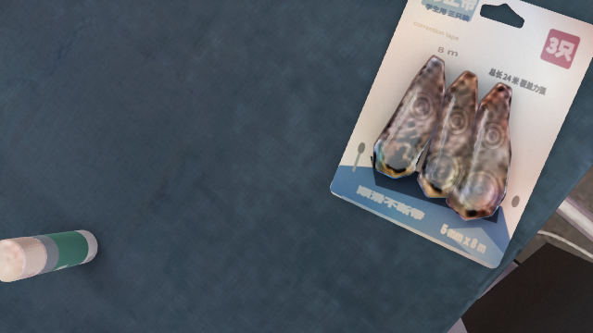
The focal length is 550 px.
the spot at pixel (438, 173) range from camera: 35.9 cm.
the spot at pixel (470, 196) / the spot at pixel (510, 67) distance: 9.1 cm.
the spot at pixel (462, 113) camera depth: 35.7 cm.
the spot at pixel (541, 118) → the spot at pixel (507, 213) length: 6.6 cm.
